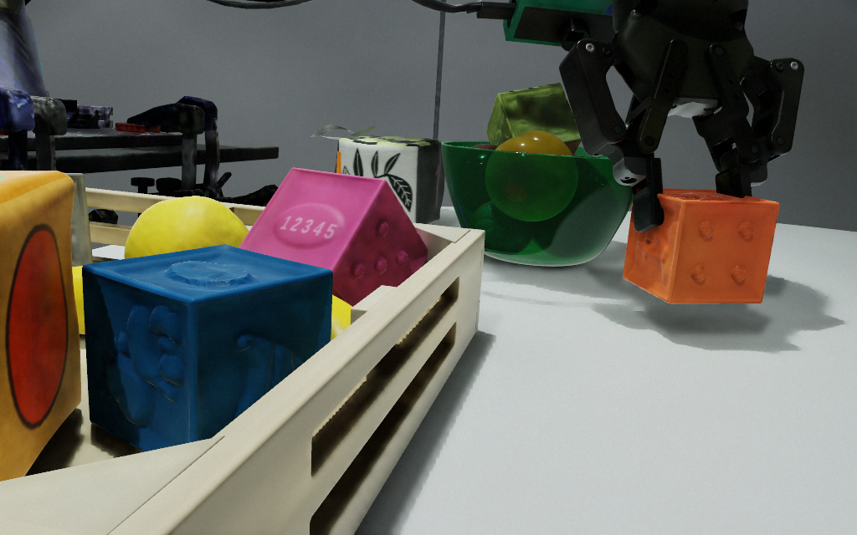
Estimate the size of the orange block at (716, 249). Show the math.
True size: about 7.4 cm
Edge pixels: (627, 237), (769, 257)
Apparent size = sqrt((769 - 627)^2 + (257 - 237)^2) = 143 px
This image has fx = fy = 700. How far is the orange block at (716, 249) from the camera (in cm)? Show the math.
Distance = focal length * true size / apparent size = 700 * 7.4 / 143 = 36.2 cm
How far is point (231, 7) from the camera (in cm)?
173.0
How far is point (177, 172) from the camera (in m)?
1.848
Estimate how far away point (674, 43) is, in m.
0.382
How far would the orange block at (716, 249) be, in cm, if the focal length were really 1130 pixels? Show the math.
Distance = focal length * true size / apparent size = 1130 * 7.4 / 143 = 58.5 cm
